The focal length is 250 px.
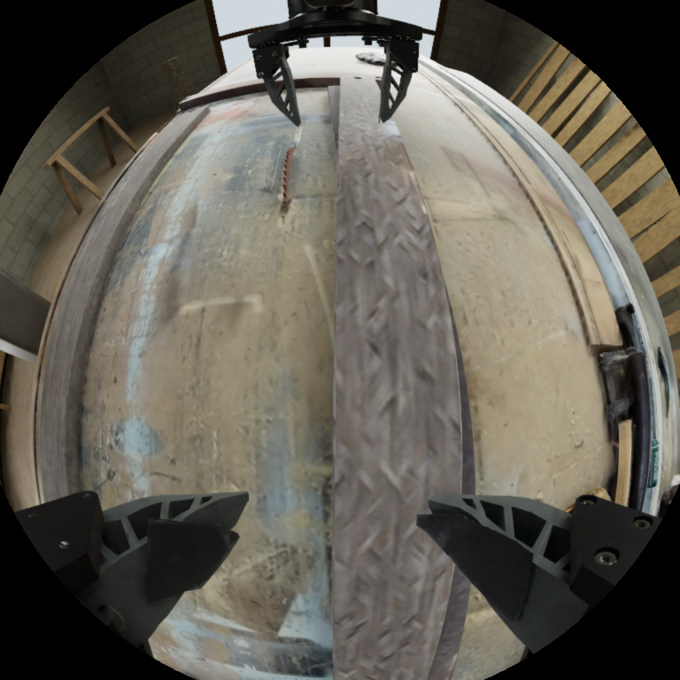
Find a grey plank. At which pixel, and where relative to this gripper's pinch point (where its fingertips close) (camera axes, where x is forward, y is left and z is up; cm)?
[382,466], offset (2.9, -2.4, 0.9)

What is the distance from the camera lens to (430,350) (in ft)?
0.441

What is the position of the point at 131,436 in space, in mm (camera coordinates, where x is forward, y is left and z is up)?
(149, 172, -80)

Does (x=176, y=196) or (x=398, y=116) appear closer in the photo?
(x=176, y=196)

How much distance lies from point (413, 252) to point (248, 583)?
265 millimetres

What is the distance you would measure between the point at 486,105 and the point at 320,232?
1.960ft

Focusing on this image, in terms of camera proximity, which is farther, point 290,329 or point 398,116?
point 398,116

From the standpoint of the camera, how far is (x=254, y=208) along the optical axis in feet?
0.725

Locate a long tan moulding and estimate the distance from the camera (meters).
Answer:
[608,329], 0.174 meters

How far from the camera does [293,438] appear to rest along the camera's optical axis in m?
0.155

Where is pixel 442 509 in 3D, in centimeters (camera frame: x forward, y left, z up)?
(7.1, -3.6, -6.0)

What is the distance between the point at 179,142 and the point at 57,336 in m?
0.364

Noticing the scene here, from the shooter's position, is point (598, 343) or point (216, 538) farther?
point (598, 343)

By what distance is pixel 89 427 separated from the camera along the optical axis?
0.148m

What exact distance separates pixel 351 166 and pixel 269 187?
97 mm

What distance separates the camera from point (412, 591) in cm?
8.8

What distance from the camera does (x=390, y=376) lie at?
130 mm

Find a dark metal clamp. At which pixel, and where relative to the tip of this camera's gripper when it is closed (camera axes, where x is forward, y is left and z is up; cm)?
[617,382], offset (7.0, -30.8, 2.5)

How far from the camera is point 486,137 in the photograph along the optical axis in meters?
0.303

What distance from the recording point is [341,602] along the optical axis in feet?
0.285
